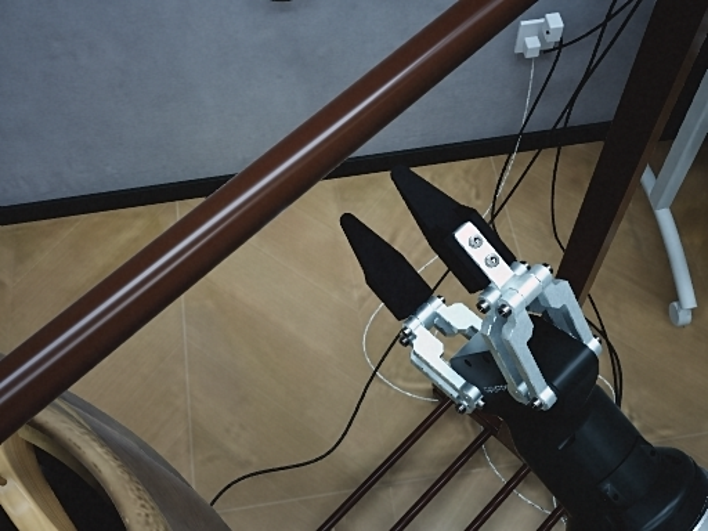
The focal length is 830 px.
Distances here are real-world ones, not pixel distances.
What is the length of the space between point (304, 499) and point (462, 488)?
324 mm

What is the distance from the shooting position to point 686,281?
1.786 m

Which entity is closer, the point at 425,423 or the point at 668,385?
the point at 425,423

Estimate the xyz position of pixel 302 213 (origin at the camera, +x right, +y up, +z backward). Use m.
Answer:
(-0.128, 0.128, -2.042)

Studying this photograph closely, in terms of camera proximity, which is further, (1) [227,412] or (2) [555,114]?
(2) [555,114]

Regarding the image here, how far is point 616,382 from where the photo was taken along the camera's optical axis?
1.788 meters

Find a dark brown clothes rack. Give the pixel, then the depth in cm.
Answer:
(425, 67), 38.3 cm

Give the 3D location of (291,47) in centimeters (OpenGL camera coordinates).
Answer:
(-12.9, 44.5, -169.4)

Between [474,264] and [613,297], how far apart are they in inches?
65.80

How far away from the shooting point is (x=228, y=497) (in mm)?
1704

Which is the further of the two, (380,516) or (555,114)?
(555,114)

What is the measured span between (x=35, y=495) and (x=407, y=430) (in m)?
1.438

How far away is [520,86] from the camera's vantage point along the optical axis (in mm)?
1910

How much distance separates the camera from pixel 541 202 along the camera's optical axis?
2.039 m

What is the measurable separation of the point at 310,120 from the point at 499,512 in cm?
145.7

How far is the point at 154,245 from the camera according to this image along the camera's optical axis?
33.6cm

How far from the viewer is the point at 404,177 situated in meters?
0.337

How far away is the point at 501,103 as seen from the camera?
1.951 metres
